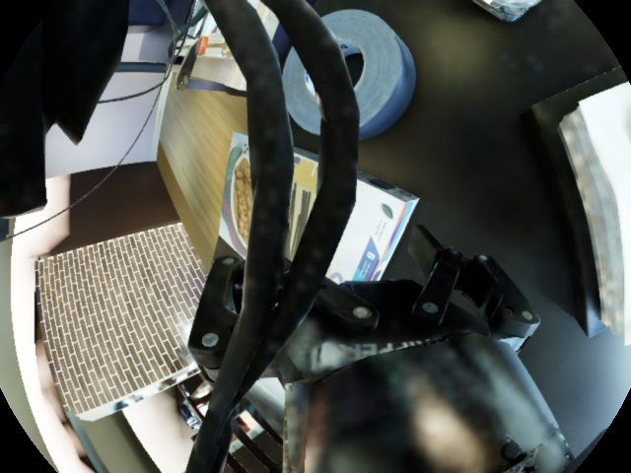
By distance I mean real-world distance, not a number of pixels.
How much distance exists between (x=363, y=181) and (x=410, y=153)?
6.4 cm

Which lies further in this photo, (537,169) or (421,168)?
(421,168)

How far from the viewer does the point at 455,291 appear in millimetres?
233

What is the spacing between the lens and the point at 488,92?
0.161 m

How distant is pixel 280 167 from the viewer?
0.079ft

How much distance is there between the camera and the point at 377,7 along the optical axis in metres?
0.194

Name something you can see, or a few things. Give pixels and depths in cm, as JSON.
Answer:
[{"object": "black stand", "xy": [573, 213], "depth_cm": 11.4}]

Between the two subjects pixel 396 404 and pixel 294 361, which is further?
pixel 294 361

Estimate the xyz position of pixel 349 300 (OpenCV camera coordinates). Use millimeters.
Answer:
(12, 22, 81)

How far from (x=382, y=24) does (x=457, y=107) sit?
112 mm

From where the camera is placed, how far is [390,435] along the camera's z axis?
2.9 centimetres

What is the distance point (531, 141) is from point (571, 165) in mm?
50

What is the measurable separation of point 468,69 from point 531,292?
23.5 centimetres

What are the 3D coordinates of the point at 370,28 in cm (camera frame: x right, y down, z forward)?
(5.4, -20.6, 17.1)

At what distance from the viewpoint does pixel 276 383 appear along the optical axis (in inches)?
22.32

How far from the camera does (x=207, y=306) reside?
0.263ft

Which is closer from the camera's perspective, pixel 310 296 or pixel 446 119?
pixel 310 296

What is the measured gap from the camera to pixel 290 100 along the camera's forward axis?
25.8 cm
